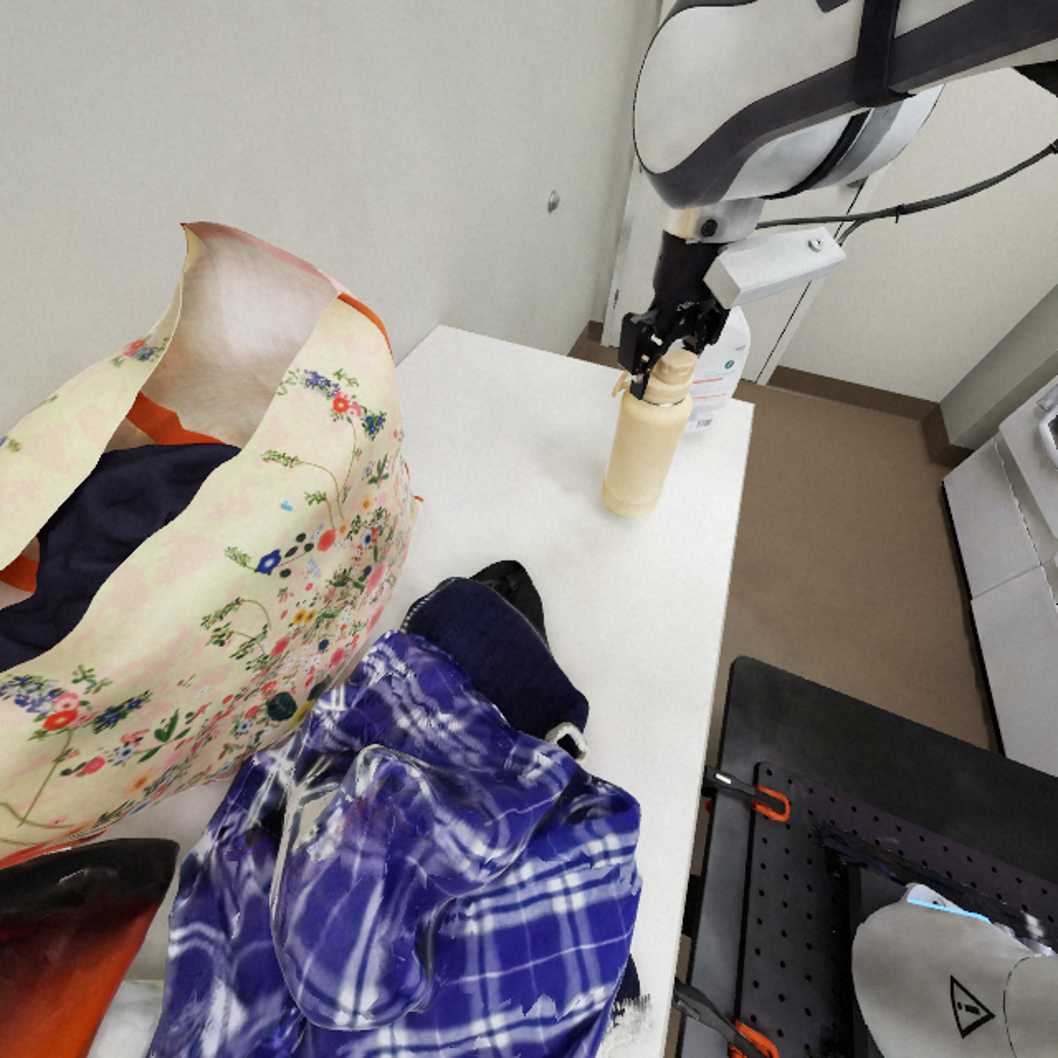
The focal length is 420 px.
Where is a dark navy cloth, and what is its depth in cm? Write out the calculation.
Pixel: (467, 615)
Edge pixels: (429, 593), (583, 731)
Apparent size = sqrt((583 - 429)**2 + (731 - 593)**2) = 207 px
Real size ~ 24.5 cm
Distance = focal length * real size / apparent size = 420 * 24.5 / 207 = 49.7 cm
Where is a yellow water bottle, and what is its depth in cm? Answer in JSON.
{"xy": [633, 475], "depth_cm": 60.2}
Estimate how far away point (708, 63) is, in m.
0.212
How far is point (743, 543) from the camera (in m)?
1.828
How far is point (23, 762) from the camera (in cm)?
23.6
